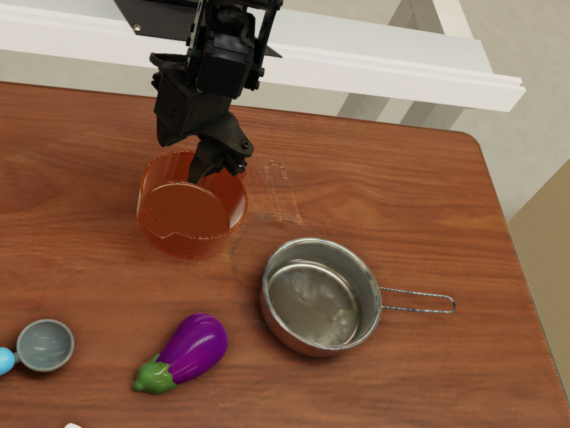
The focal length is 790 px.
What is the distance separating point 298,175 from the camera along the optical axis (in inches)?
28.11

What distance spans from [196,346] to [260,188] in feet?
0.589

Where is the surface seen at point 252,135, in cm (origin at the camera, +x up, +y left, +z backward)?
(7.2, 2.9, -72.4)

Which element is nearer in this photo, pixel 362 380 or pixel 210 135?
pixel 210 135

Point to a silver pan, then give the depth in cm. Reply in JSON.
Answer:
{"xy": [307, 288], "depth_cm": 64.5}

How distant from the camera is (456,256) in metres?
0.720

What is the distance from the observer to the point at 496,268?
2.389 ft

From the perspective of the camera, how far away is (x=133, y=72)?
5.477ft

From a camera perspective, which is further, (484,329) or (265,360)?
(484,329)

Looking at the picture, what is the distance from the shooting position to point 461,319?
2.234ft

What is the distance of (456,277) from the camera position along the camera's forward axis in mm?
706

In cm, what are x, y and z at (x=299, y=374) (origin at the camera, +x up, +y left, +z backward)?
(-12.2, -1.1, -60.0)

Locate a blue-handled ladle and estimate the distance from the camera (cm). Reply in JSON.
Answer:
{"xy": [34, 349], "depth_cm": 54.2}

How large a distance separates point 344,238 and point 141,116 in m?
0.208

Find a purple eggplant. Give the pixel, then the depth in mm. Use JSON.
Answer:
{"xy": [186, 365], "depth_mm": 557}

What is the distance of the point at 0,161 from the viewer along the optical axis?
622 mm

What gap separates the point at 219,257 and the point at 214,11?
0.712ft

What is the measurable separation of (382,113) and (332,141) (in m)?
1.123

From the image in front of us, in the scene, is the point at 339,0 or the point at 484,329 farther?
the point at 339,0

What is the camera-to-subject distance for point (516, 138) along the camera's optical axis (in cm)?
195.7
